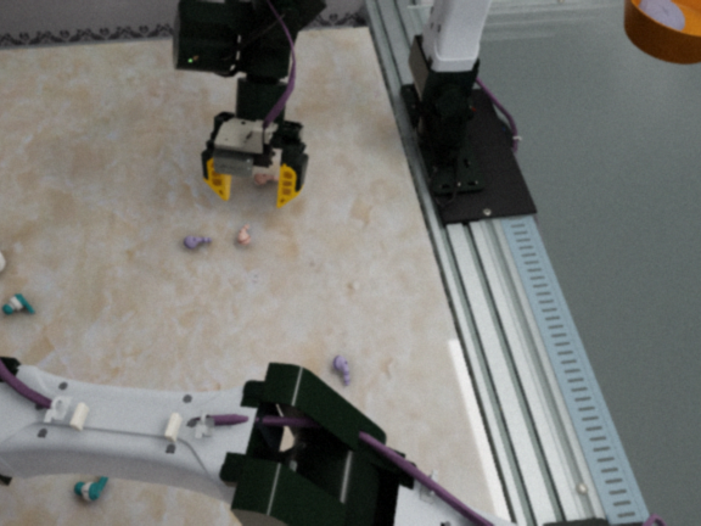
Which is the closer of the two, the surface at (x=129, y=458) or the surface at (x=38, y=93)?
The surface at (x=129, y=458).
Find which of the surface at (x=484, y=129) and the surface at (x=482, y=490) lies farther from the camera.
The surface at (x=484, y=129).
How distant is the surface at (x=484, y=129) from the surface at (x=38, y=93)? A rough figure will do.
62 centimetres.
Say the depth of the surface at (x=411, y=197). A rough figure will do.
95 centimetres.
